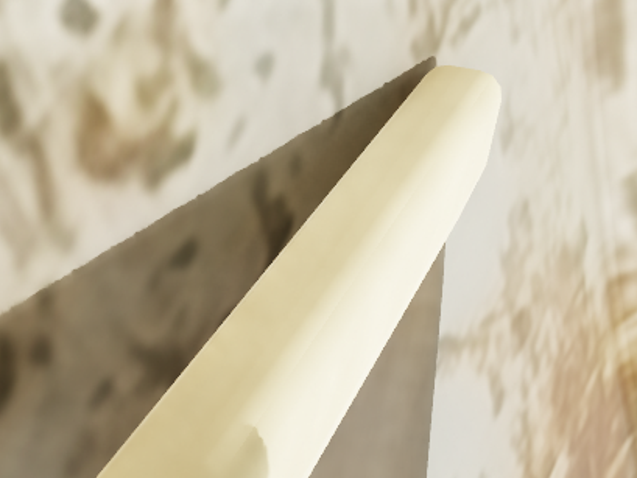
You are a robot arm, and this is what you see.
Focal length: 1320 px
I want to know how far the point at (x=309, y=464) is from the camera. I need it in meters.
approximately 0.144 m

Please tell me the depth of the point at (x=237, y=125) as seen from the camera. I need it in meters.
approximately 0.169 m

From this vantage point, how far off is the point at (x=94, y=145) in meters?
approximately 0.143 m

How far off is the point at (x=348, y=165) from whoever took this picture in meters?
approximately 0.201 m

